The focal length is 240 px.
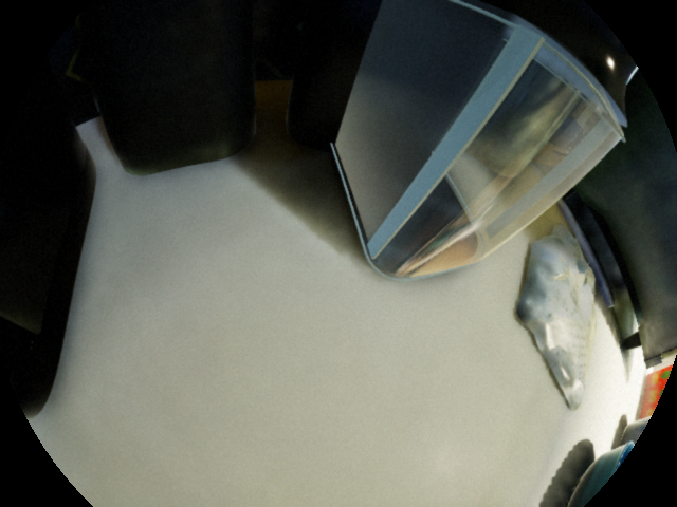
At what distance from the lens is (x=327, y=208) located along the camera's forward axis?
121 mm

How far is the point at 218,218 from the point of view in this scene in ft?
0.343

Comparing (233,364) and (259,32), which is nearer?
(233,364)

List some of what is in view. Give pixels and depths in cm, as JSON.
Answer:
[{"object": "crumpled plastic bag", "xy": [564, 274], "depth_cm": 12.3}]

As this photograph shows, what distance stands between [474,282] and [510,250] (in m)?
0.054

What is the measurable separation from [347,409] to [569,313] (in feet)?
0.523

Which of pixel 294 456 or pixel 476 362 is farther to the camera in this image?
pixel 476 362

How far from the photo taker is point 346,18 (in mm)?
71

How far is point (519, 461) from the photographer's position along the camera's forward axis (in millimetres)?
73

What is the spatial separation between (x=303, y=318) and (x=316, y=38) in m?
0.128

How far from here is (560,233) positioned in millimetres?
162

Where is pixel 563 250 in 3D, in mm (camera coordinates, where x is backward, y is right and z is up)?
(-143, 189, 2)

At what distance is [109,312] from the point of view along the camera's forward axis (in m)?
0.070

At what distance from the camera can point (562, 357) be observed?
102 millimetres

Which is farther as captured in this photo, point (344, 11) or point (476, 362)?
point (476, 362)

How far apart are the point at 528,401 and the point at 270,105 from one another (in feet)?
0.879

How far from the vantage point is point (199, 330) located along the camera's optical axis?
8.0 centimetres

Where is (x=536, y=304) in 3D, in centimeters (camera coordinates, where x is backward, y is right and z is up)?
(-11.5, 12.5, -3.2)
